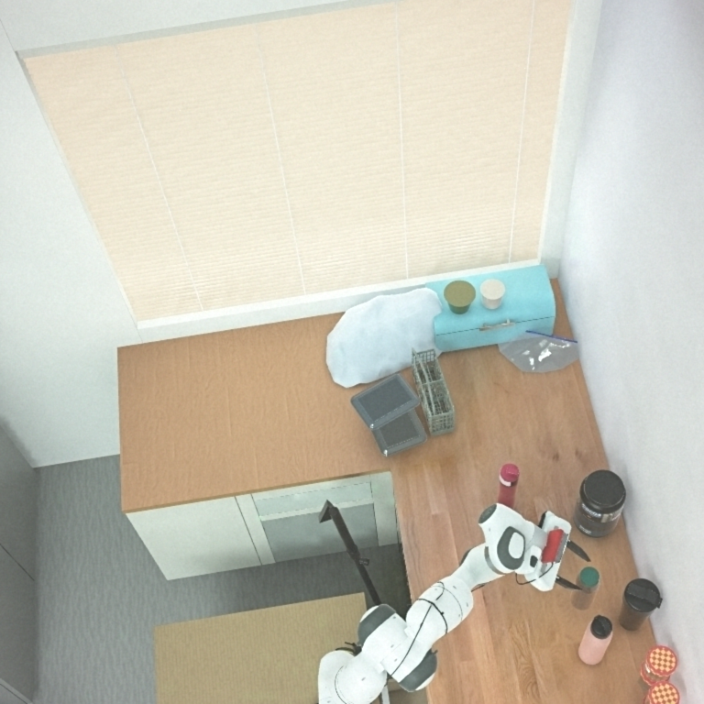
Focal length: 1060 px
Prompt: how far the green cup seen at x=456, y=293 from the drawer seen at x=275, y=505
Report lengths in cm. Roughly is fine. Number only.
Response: 90

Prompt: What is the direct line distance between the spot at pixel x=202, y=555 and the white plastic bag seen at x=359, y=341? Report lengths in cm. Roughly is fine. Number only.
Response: 98

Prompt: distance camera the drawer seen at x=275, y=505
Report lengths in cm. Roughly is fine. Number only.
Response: 346

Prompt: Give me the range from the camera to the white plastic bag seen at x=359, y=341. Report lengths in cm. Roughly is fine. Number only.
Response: 340

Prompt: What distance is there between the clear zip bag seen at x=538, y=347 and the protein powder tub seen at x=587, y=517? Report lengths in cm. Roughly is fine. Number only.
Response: 63

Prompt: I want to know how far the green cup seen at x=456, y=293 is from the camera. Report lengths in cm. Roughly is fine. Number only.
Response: 334

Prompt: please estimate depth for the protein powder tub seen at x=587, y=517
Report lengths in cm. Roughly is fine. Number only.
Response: 305

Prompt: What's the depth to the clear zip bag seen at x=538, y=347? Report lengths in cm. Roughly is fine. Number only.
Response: 345

